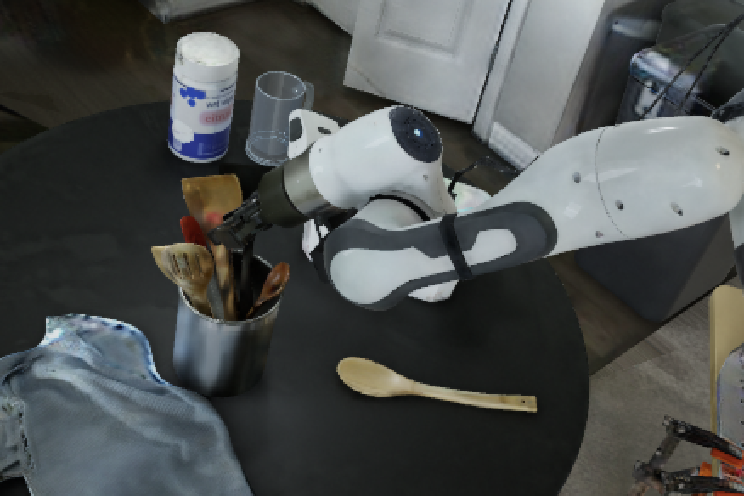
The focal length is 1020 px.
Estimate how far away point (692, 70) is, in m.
2.498
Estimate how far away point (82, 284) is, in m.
1.550
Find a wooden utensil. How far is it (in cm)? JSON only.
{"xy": [194, 286], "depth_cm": 129.9}
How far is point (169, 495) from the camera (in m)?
1.277
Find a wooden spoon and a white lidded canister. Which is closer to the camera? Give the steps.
Wooden spoon: pixel (366, 377), depth ≈ 148.6 cm
White lidded canister: pixel (202, 135), depth ≈ 178.3 cm
Comparison: 148.6 < 178.3
Closer to the camera: wooden spoon
